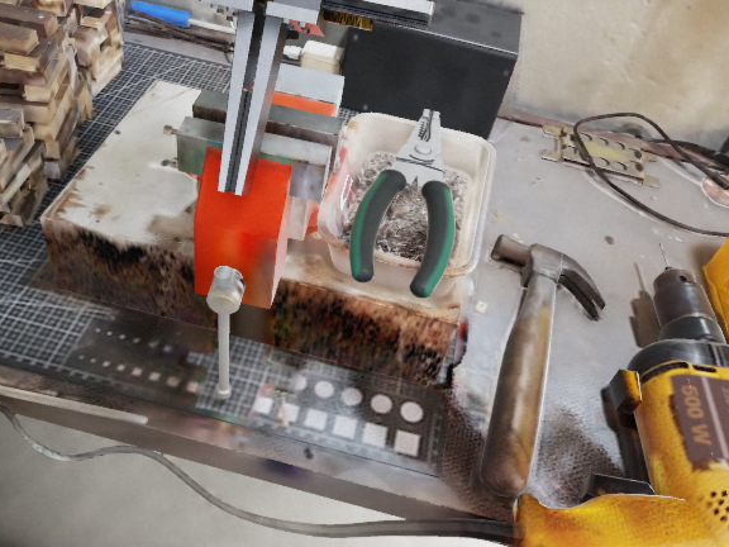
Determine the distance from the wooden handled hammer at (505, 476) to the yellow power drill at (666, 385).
approximately 5.3 in
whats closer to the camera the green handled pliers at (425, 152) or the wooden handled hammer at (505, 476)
the wooden handled hammer
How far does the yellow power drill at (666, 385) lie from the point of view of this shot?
approximately 18.7 in
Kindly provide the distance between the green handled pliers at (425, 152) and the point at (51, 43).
approximately 12.8 in
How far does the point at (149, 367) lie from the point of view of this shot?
approximately 18.8 in
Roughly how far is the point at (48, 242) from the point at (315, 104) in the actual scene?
approximately 8.5 in
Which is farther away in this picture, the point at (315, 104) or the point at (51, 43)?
the point at (51, 43)
